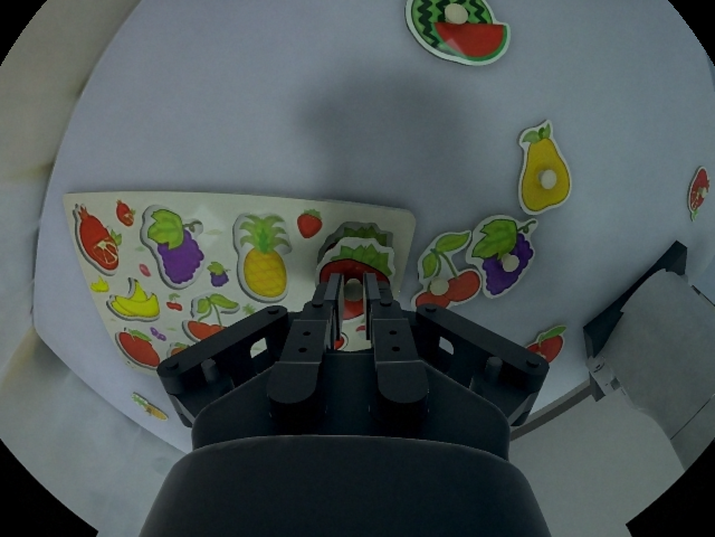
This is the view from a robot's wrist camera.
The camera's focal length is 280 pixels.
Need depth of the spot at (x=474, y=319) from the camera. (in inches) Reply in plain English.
Its depth is about 8.5 inches.

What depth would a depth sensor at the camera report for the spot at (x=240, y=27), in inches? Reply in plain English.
4.3 inches.

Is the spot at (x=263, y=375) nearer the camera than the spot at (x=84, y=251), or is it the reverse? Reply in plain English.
The spot at (x=263, y=375), by the look of it.

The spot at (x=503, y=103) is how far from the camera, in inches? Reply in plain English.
Approximately 5.3 inches.

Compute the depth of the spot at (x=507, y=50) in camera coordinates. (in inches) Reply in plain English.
Looks like 4.6 inches.

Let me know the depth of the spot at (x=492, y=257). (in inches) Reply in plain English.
About 7.2 inches from the camera.

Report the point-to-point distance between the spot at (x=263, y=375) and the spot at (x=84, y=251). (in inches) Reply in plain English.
approx 9.9 inches

